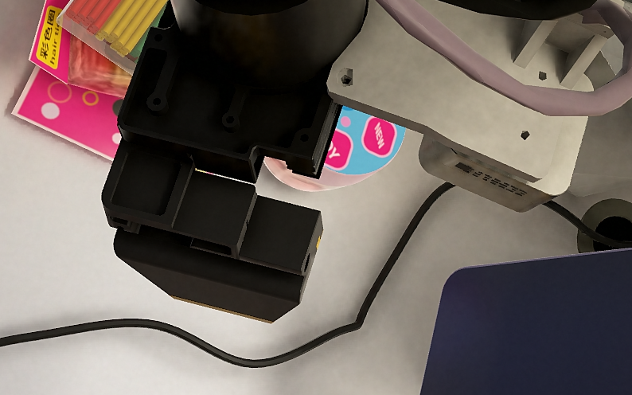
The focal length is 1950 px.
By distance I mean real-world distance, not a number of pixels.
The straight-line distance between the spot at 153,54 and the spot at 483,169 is 104 millimeters.
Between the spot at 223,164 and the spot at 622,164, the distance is 496 millimeters.
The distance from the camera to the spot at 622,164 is 1030 millimeters.
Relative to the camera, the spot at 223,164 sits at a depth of 571 millimeters.
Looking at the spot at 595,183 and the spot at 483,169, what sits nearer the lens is the spot at 483,169.
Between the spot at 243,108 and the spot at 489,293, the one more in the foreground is the spot at 243,108.
